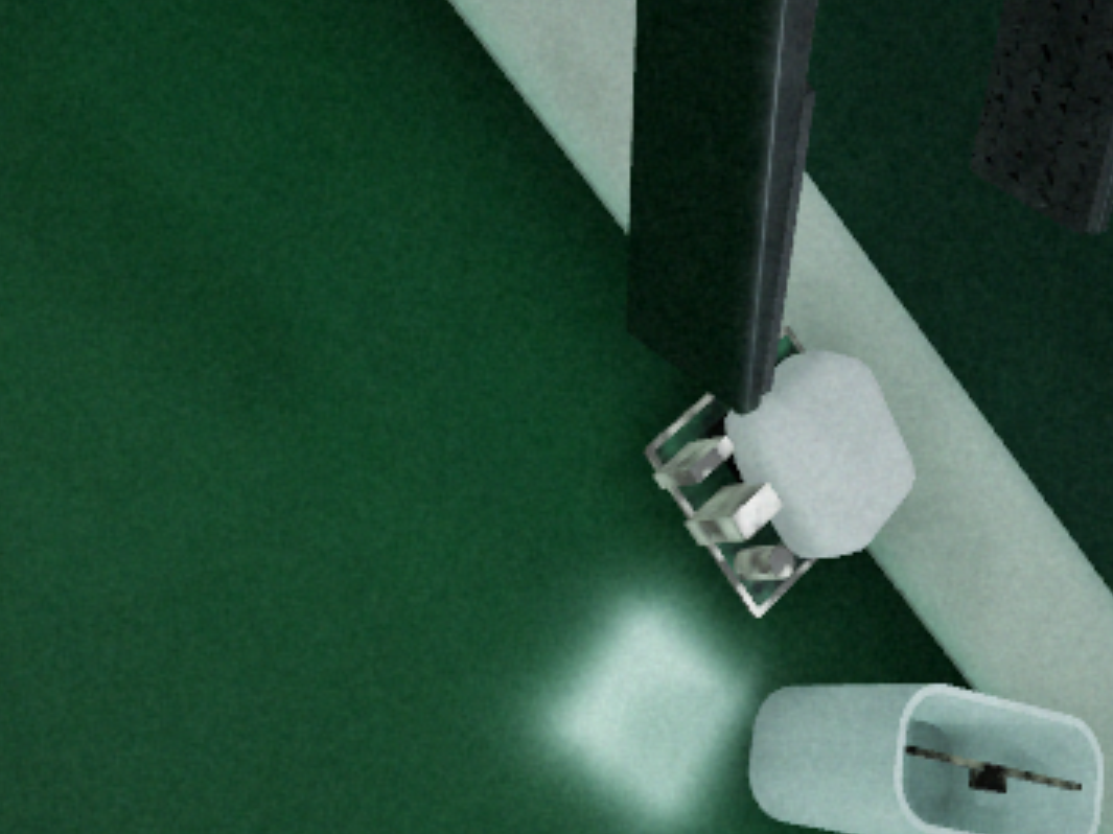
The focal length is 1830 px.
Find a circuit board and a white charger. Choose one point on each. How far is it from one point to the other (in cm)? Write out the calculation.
Circuit board: at (851, 471), depth ~ 32.5 cm
White charger: at (835, 779), depth ~ 30.7 cm
Offset across the image ~ 5.0 cm
Depth offset = 32.5 - 30.7 = 1.8 cm
Distance = sqrt(offset across the image**2 + depth offset**2) = sqrt(5.0**2 + 1.8**2) = 5.3 cm
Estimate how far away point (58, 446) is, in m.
0.273
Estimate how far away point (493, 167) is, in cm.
32.4
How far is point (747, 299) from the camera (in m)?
0.243
